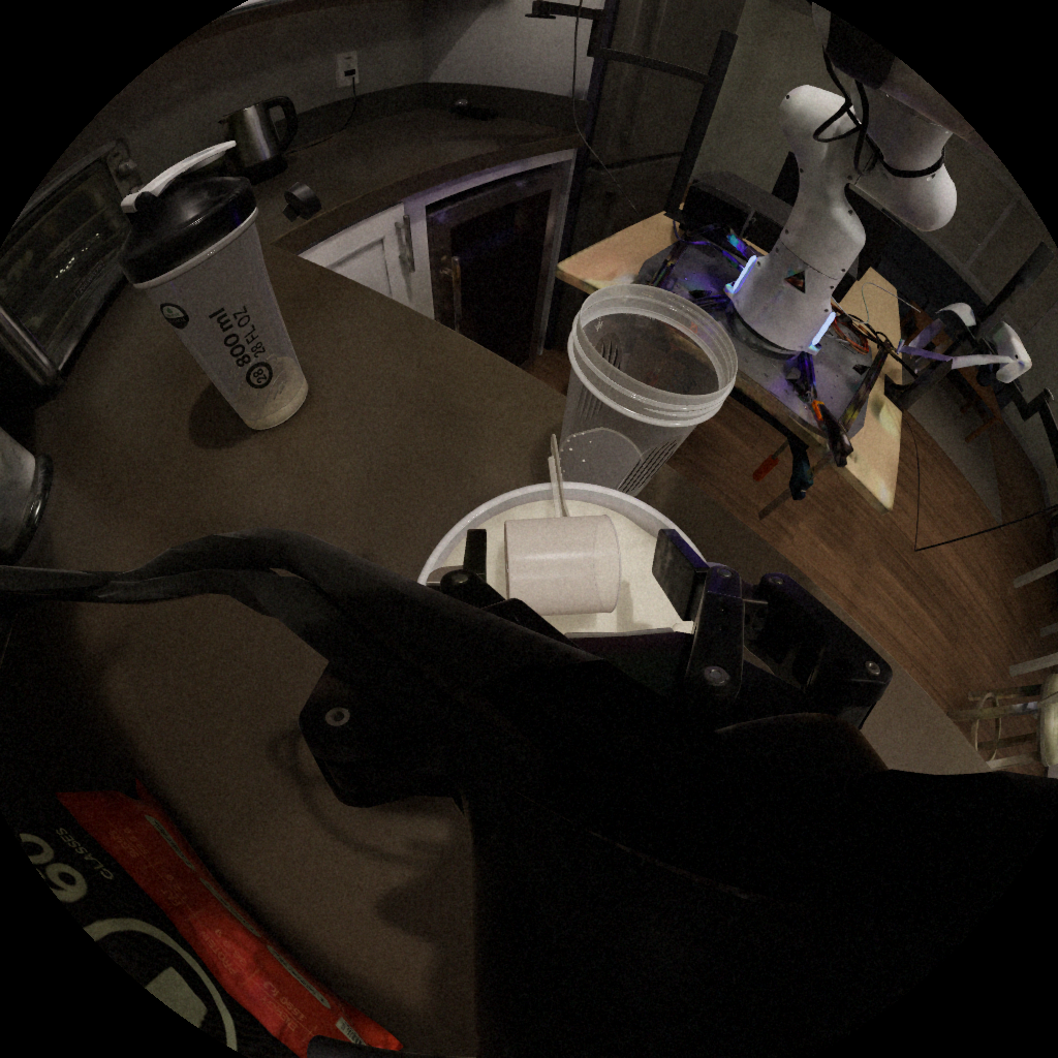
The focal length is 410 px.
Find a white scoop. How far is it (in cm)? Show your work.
Location: (552, 558)
Edge pixels: (504, 527), (612, 522)
Size in pixels = √((612 - 504)² + (527 - 522)²) = 108 px
Physical size ≈ 4.7 cm
Depth = focal length × physical size / size in pixels = 410 × 4.7 / 108 = 17.8 cm
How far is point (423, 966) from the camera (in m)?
0.156
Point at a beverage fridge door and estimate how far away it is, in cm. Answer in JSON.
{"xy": [505, 250], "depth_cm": 91.7}
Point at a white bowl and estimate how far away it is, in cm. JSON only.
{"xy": [438, 562], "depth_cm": 20.1}
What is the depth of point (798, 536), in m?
1.387
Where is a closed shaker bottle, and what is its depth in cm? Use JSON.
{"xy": [222, 309], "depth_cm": 18.0}
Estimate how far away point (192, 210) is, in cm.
11.9
